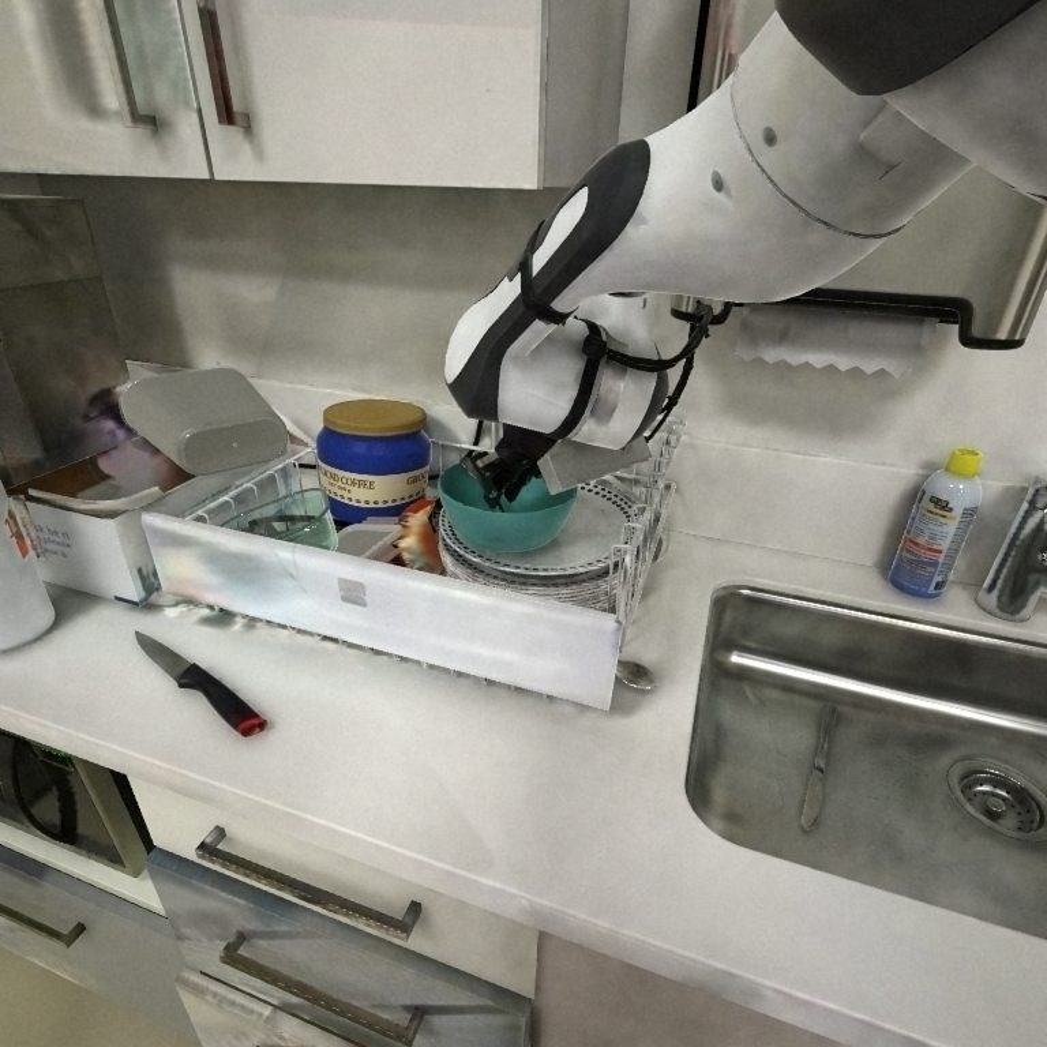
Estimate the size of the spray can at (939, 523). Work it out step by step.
Actual size ≈ 17.1 cm
Edge pixels: (912, 596), (958, 475)
Apparent size = sqrt((958 - 912)^2 + (596 - 475)^2) = 129 px
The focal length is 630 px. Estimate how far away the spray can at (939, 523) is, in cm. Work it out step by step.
Distance = focal length * actual size / apparent size = 630 * 17.1 / 129 = 83.5 cm
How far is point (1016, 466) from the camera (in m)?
0.804
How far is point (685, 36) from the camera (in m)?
0.719
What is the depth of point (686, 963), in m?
0.447
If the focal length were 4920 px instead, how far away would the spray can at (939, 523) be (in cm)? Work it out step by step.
Distance = focal length * actual size / apparent size = 4920 * 17.1 / 129 = 652.2 cm
